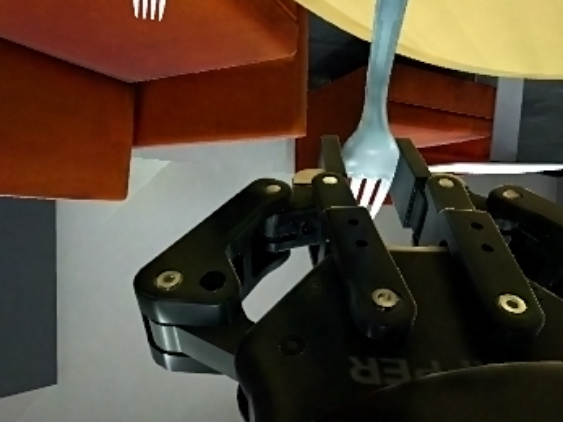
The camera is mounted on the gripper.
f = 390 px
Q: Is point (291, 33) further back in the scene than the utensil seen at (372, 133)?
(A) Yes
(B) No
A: A
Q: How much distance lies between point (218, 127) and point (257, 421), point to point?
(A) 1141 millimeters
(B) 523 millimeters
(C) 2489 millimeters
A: A
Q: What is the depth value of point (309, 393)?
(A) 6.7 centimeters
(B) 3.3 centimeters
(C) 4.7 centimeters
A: A
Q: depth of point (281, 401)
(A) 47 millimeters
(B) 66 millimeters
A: B
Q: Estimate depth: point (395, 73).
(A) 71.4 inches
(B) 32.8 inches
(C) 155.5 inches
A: A
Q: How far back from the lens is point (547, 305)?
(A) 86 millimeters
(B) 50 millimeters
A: A
